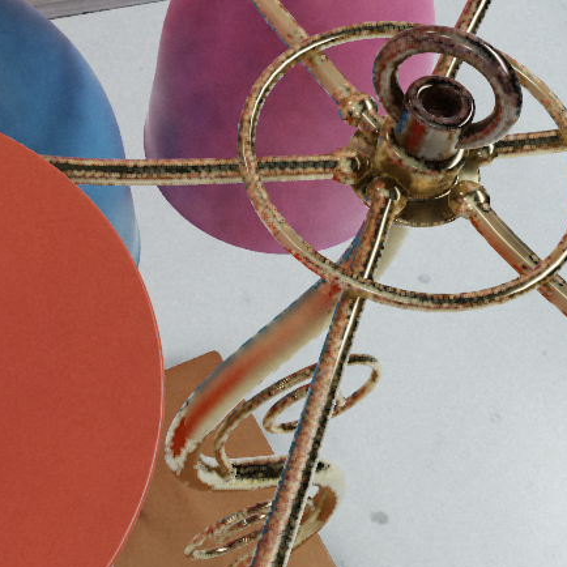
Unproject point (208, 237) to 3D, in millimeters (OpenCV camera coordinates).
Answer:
(-37, -23, 539)

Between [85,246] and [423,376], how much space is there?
0.40m

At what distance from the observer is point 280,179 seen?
0.565 ft

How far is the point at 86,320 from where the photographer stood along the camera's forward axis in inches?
4.94

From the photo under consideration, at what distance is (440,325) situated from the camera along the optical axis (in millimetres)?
535

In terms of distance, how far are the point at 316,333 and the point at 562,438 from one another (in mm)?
334

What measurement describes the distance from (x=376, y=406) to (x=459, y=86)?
352mm

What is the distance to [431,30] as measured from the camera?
153 mm

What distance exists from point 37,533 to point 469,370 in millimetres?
427

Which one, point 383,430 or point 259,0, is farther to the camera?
point 383,430

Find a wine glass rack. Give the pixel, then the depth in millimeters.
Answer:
(259, 554), 127 millimeters

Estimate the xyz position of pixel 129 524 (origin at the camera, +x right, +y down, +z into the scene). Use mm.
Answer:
(-16, 25, 115)

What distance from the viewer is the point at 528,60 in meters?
0.63

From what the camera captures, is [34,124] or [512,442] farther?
[512,442]

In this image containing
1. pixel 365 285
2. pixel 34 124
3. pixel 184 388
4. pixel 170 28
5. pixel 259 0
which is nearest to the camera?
pixel 365 285

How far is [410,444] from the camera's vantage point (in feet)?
1.64

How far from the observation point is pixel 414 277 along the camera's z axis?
54.7 cm

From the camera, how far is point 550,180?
23.29 inches
